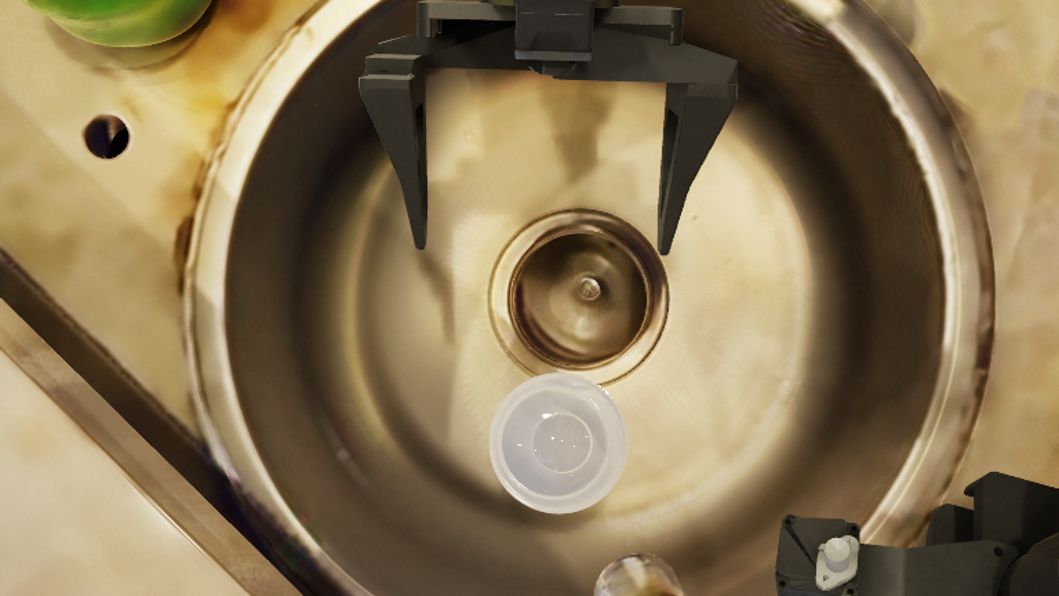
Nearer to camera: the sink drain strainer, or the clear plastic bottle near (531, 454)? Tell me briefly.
It's the clear plastic bottle.
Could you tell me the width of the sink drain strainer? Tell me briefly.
That'd be about 8.3cm.
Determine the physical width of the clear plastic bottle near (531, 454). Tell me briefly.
My estimate is 6.6cm.
